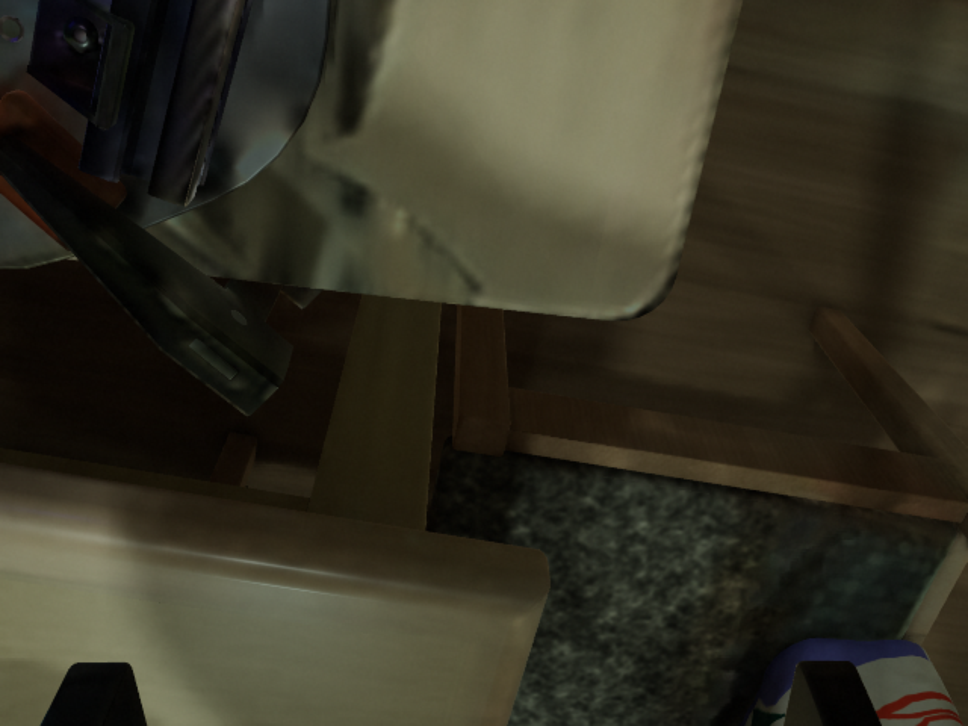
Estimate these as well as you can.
[request] How much does the wrist need to advance for the fingertips to be even with the surface at (127, 575)? Answer in a sentence.
[reply] In the pointing direction, the distance still to close between the jaws and the surface at (127, 575) is 6.4 inches.
[request] Say how the jaws should travel, in their own frame, to arrive at the surface at (111, 268). Answer in a sentence.
[reply] The gripper-frame move from the fingertips to the surface at (111, 268) is 4.0 inches left, 0.0 inches up and 5.6 inches forward.
[request] Along the tool's pointing axis, how far past the tip is the surface at (321, 569)? Answer in a sentence.
[reply] The remaining forward travel before the fingers are even with the surface at (321, 569) is 6.6 inches.
[request] The surface at (321, 569) right of the gripper?
[reply] No
[request] how much to nudge the hand left or right for the surface at (127, 575)
Answer in a sentence.
[reply] The left/right displacement of the surface at (127, 575) relative to the tool tip is 5.0 inches left.
